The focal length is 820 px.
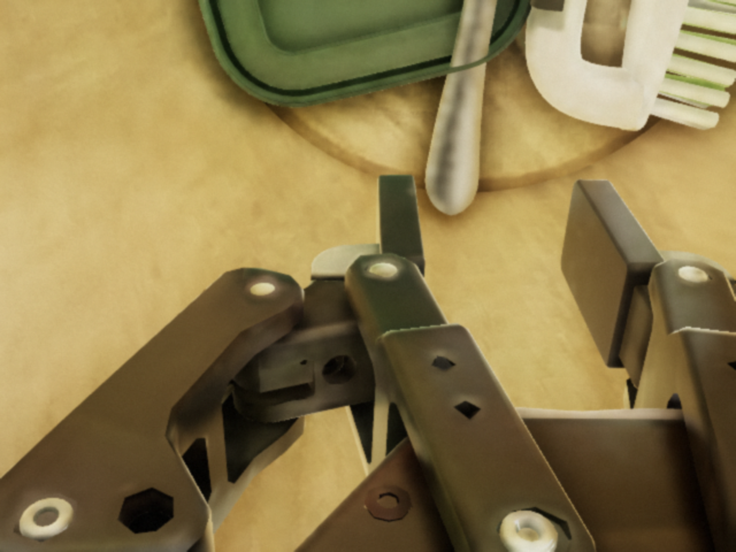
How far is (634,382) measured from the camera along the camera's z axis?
0.136 metres

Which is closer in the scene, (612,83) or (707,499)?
(707,499)

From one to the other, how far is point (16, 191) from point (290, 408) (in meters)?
0.083

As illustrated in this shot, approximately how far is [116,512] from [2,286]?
3.66 inches

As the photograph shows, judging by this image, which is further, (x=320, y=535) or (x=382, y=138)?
(x=382, y=138)

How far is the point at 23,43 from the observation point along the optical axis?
0.172m

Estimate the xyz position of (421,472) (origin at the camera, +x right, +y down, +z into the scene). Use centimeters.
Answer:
(0.6, 2.2, 9.1)

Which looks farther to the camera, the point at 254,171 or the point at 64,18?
the point at 254,171

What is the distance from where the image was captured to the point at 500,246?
0.229 metres

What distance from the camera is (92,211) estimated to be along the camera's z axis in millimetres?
181

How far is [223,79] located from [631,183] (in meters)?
0.116

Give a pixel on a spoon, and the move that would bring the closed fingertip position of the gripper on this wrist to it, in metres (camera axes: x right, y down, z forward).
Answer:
(460, 90), offset (0.000, -0.038, 0.046)

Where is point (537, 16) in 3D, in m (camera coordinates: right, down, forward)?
(0.043, -0.066, 0.206)

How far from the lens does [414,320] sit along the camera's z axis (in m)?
0.113

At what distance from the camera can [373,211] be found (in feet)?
0.755

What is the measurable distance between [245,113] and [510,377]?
9.9cm

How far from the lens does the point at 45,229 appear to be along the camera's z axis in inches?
6.72

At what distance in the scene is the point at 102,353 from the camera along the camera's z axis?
0.170m
